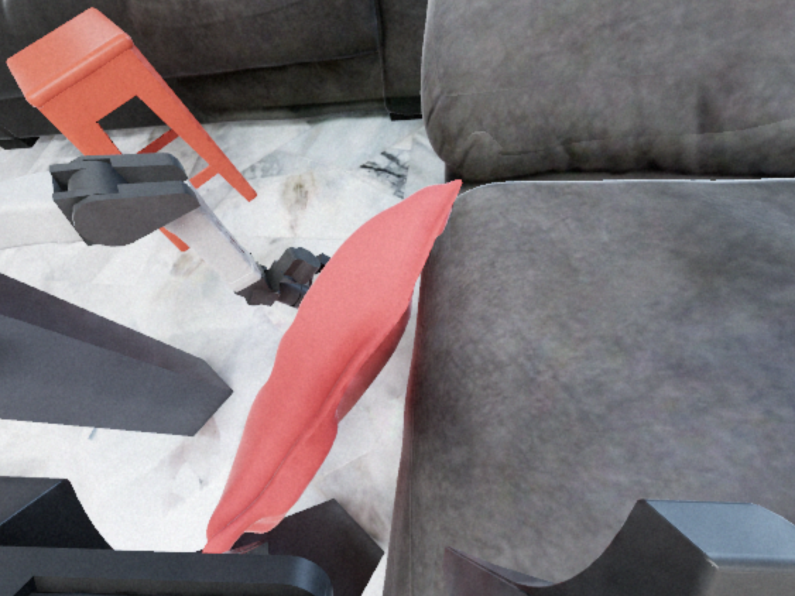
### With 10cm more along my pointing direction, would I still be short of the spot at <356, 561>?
yes

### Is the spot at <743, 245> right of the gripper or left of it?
right

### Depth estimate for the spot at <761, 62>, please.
about 24.1cm

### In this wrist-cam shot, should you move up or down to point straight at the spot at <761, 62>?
up

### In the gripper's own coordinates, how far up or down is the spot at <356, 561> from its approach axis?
34.9cm down

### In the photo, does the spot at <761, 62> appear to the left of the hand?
no

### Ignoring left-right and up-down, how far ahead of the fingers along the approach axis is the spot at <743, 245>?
about 14.9cm

